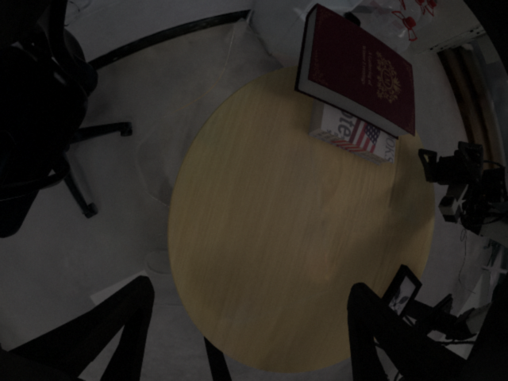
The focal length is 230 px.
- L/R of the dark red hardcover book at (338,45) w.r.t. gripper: right
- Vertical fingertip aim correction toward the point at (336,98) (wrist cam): up
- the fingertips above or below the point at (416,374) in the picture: above
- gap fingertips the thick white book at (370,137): 34.2 cm
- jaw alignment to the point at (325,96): right 9.6 cm / up 5.7 cm
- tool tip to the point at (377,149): 34.8 cm
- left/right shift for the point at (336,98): right 11.2 cm
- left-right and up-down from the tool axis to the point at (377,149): right 20.1 cm / down 2.3 cm
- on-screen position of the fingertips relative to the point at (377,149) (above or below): below
